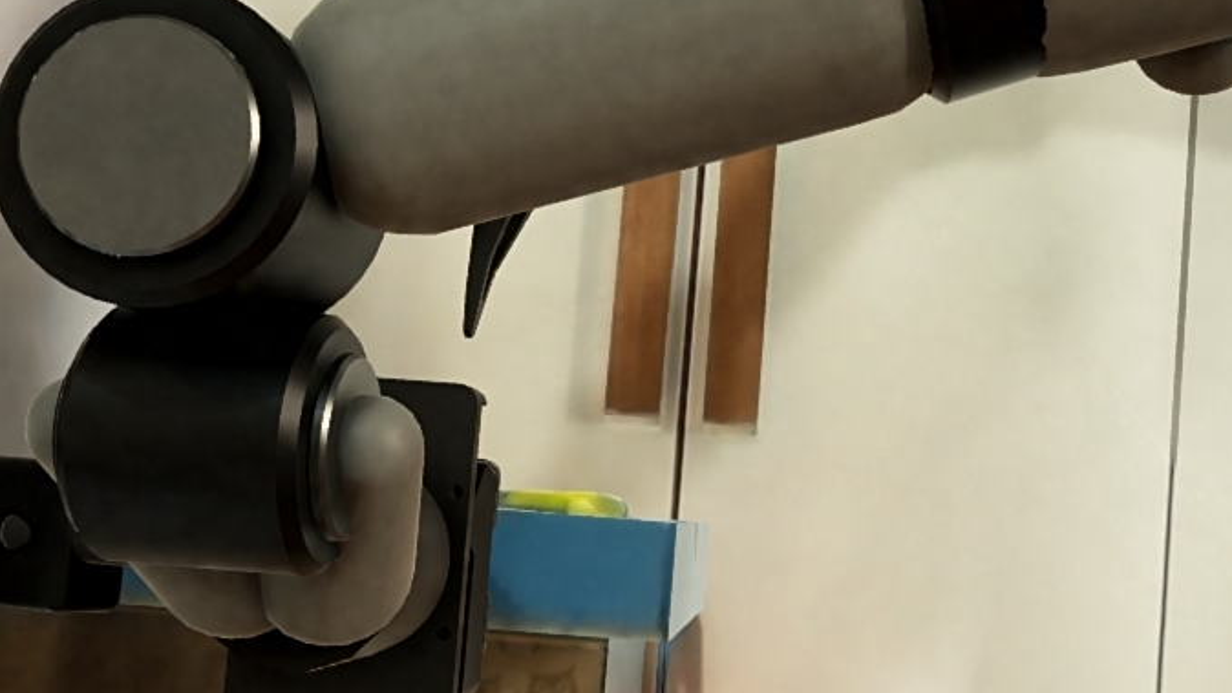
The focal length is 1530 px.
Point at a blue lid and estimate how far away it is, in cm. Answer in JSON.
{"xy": [598, 582], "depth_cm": 53.5}
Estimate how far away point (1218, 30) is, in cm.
31.0
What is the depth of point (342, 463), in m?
0.33
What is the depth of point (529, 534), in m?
0.54
